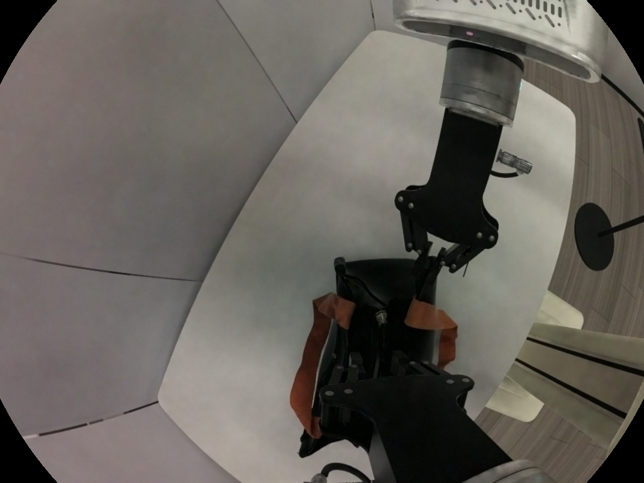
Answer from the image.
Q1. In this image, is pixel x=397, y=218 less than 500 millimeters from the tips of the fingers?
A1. Yep.

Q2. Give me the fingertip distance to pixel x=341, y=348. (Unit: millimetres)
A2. The fingertips are 62 millimeters from pixel x=341, y=348.

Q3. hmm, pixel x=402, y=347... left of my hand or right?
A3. That's right.

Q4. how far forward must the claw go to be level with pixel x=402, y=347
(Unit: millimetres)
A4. Around 37 millimeters forward.

